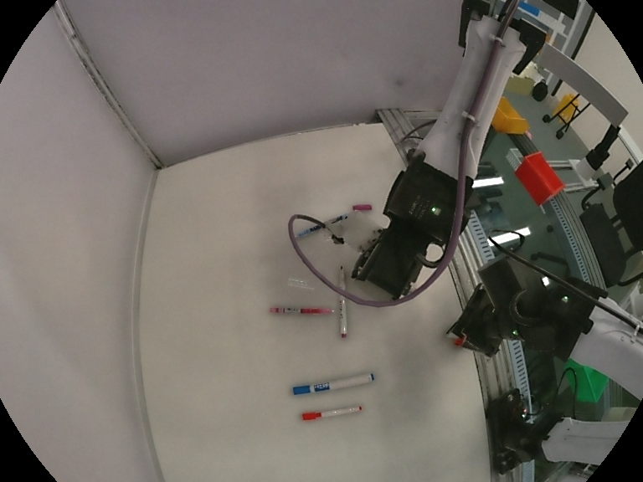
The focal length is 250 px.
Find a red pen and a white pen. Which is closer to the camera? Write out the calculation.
Red pen: at (277, 310), depth ≈ 44.3 cm
White pen: at (328, 386), depth ≈ 37.6 cm
Comparison: 37.6 < 44.3
Closer: white pen
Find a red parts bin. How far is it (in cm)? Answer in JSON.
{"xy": [541, 179], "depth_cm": 47.5}
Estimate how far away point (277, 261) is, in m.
0.495
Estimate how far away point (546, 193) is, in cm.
47.5
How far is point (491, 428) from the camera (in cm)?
31.6
